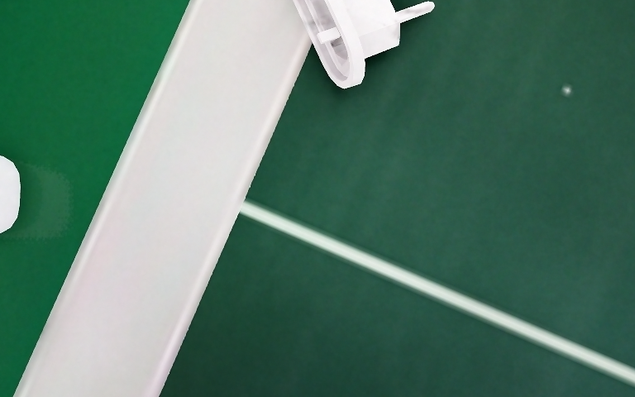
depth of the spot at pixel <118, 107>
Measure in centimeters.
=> 24.1 centimeters
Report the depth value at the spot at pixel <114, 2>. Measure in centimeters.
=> 24.4 centimeters
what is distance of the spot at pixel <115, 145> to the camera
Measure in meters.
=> 0.240 meters
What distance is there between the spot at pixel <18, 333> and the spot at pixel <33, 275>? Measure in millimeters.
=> 19 millimeters
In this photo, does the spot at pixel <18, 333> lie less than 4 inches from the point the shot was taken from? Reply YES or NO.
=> NO
